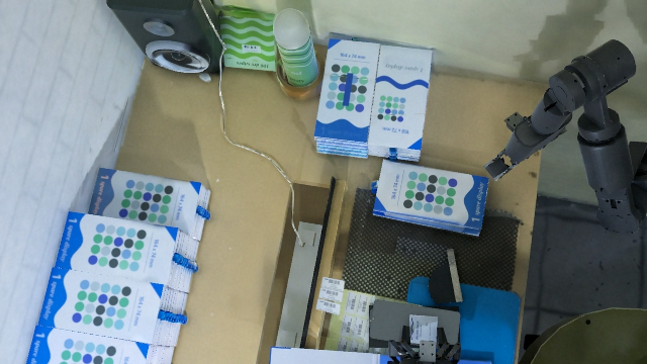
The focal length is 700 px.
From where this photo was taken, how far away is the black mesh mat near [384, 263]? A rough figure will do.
about 1.4 metres
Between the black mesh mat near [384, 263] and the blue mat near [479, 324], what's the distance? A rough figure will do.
about 0.2 metres
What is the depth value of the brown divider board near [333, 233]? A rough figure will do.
about 1.3 metres
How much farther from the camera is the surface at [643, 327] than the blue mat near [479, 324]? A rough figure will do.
about 0.5 metres
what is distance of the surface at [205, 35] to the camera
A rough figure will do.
about 1.4 metres
